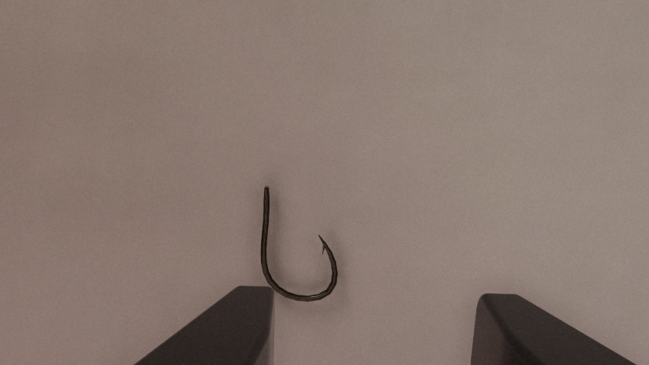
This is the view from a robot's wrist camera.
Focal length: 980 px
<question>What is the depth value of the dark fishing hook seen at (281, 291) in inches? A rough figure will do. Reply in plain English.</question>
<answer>It's roughly 5 in from the lens.</answer>
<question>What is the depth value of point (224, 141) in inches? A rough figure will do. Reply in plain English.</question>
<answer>It's roughly 5 in from the lens.</answer>
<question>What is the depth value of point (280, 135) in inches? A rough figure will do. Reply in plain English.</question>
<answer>It's roughly 5 in from the lens.</answer>
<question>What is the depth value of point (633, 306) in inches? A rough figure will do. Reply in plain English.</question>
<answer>It's roughly 6 in from the lens.</answer>
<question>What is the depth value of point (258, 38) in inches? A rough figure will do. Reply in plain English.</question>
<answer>It's roughly 5 in from the lens.</answer>
